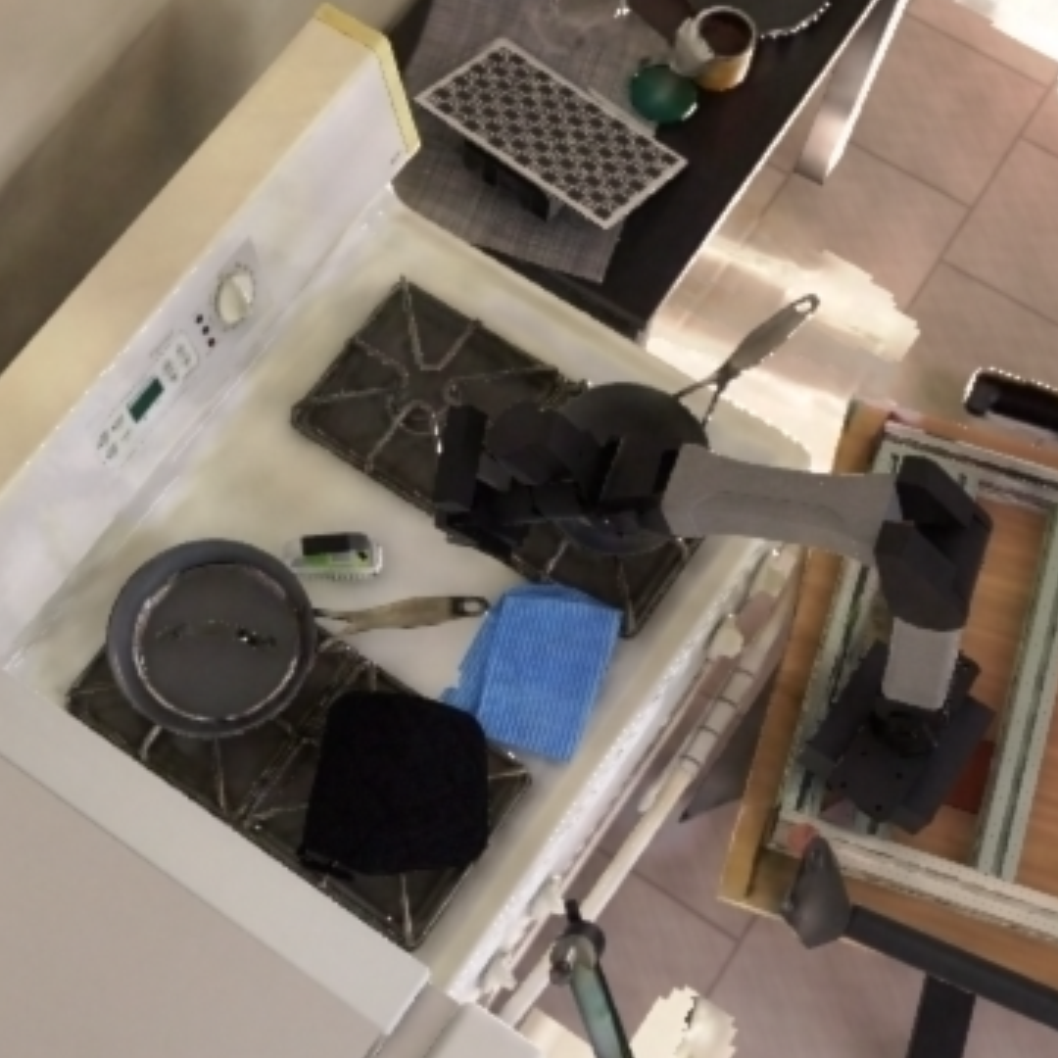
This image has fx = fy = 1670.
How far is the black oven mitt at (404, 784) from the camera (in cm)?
163.4
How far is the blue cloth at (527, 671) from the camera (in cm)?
180.1
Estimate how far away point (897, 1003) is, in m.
2.479
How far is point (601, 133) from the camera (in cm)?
209.6
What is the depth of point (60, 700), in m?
1.710
